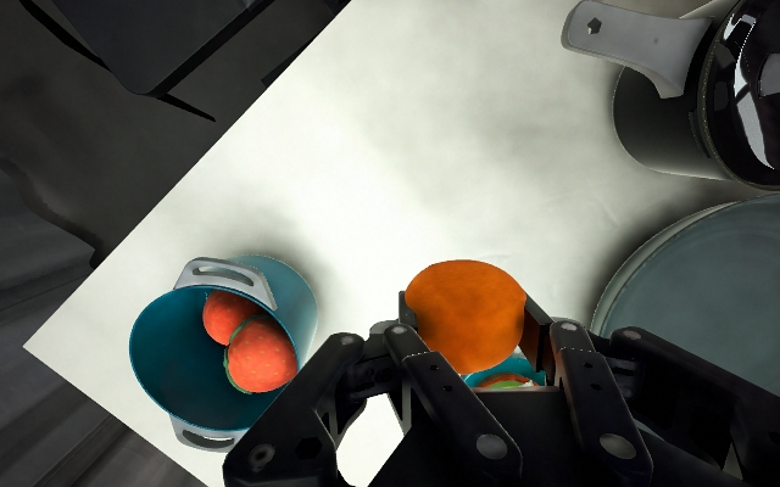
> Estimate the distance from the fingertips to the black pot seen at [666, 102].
roughly 0.177 m
